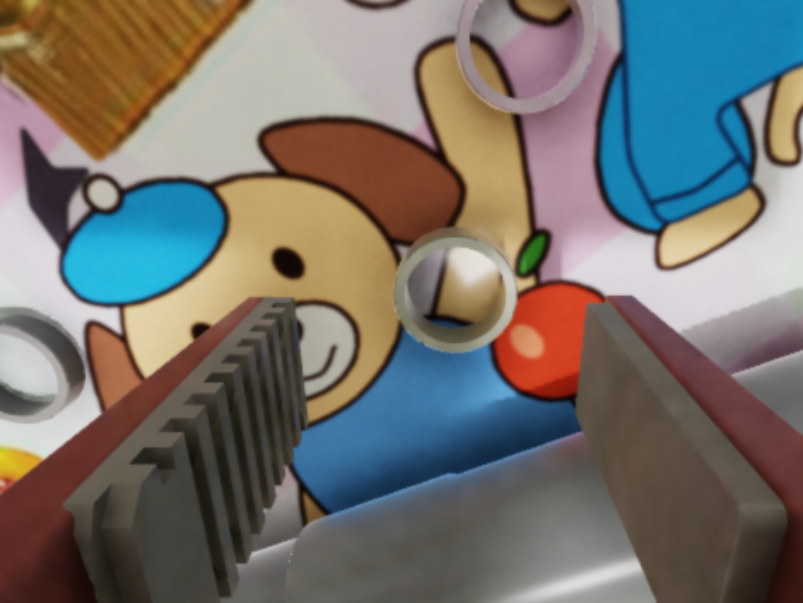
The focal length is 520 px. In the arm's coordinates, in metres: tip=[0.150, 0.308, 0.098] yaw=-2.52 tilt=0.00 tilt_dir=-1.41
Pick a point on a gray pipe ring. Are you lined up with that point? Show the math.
Gray pipe ring: pixel (445, 344)
Spot straight below the gripper: (442, 282)
Gap right in the picture ≈ 0.001 m
Gap up in the picture ≈ -0.011 m
Picture right, in the arm's axes = (cos(yaw), sin(yaw)) = (cos(-2.52), sin(-2.52)) = (-0.813, -0.582)
Picture up, in the arm's axes = (-sin(yaw), cos(yaw)) = (0.582, -0.813)
Move = gap right × picture right + gap up × picture up = 0.001 × (-0.813, -0.582) + (-0.011) × (0.582, -0.813) = (-0.007, 0.008) m
Goal = tip + move = (0.150, 0.308) + (-0.007, 0.008) = (0.143, 0.316) m
Length of the move = √((-0.007)² + 0.008²) = 0.011 m
Lined up (within 0.02 m)? 0.011 < 0.02, so yes
